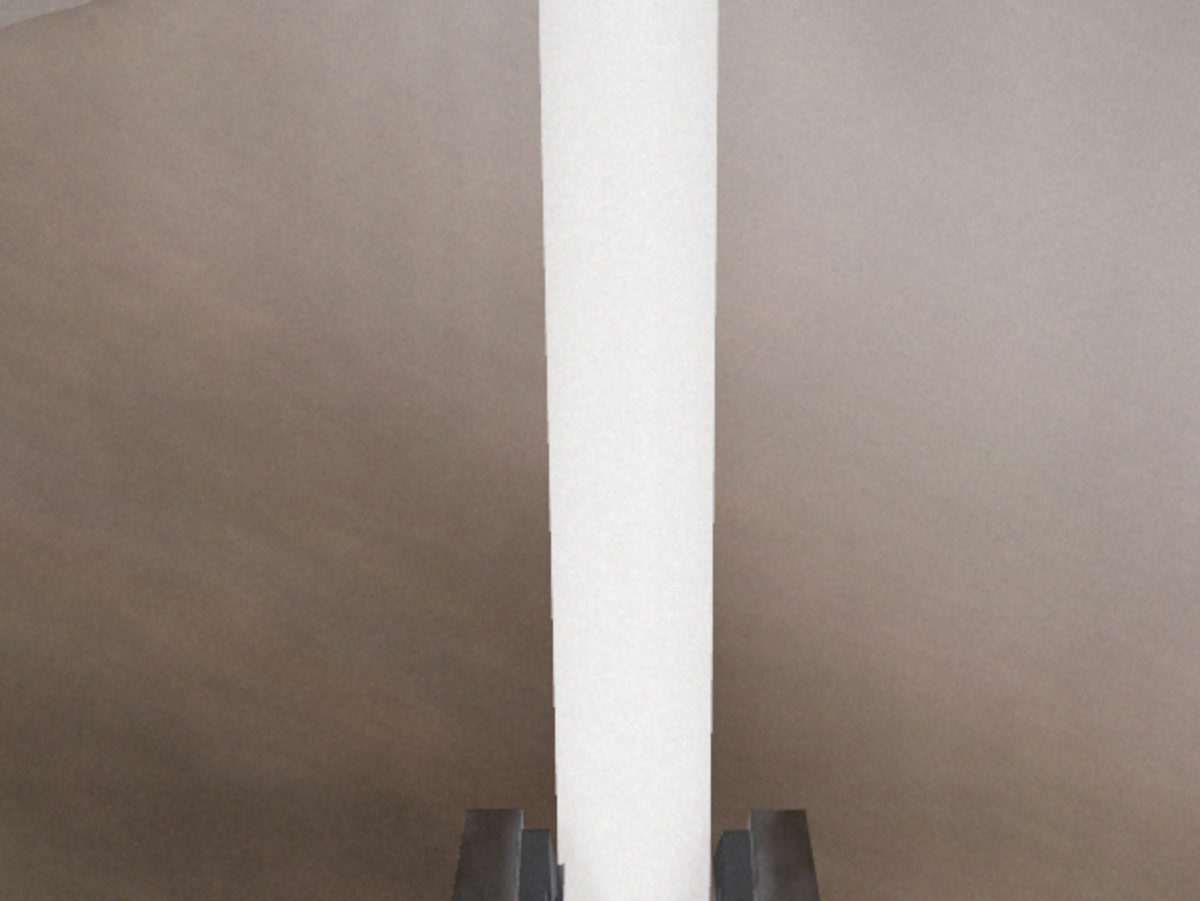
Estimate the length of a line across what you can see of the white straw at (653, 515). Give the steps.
True size ≈ 1.1 cm
Edge pixels: (551, 515), (712, 515)
Apparent size = 712 - 551 = 161 px
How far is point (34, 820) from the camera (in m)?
0.27
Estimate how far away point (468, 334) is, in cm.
24.2
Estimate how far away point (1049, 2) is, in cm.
22.3
